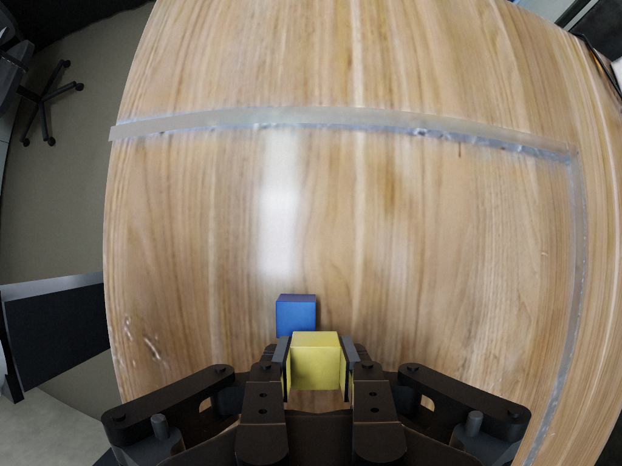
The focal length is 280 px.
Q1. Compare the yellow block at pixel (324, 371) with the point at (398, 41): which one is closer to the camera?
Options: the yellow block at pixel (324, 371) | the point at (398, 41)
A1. the yellow block at pixel (324, 371)

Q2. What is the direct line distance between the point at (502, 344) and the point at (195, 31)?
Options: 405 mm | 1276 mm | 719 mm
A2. 405 mm

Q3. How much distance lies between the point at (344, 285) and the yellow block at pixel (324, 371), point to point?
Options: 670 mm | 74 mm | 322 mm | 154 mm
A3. 74 mm

